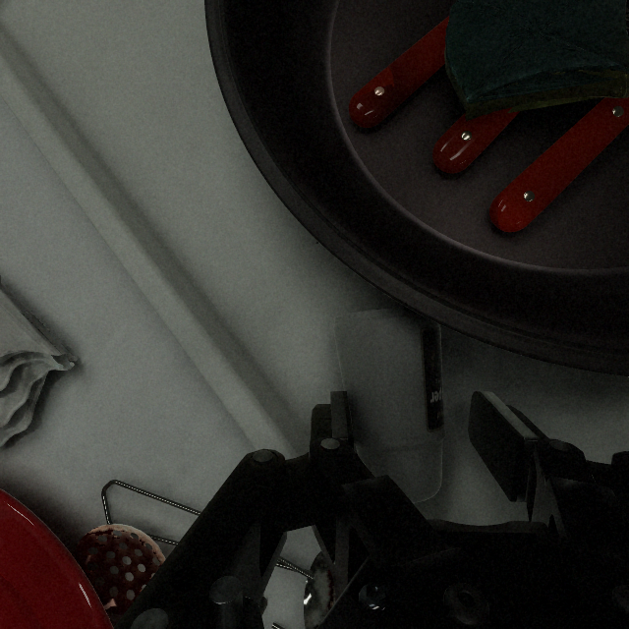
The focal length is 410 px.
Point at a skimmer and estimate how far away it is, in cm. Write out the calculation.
Pixel: (84, 558)
Endpoints: (81, 538), (143, 585)
Size in the image = √((143 − 81)² + (585 − 538)²) = 78 px
True size ≈ 3.6 cm
Distance = focal length × true size ÷ size in the image = 410 × 3.6 ÷ 78 = 18.9 cm
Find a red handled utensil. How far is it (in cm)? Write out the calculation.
Pixel: (602, 123)
Endpoints: (548, 148), (576, 176)
Size in the image = √((576 − 548)² + (176 − 148)²) = 40 px
True size ≈ 1.6 cm
Distance = focal length × true size ÷ size in the image = 410 × 1.6 ÷ 40 = 16.4 cm
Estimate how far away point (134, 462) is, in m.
0.200
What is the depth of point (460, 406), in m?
0.178
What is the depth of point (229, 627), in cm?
7.0
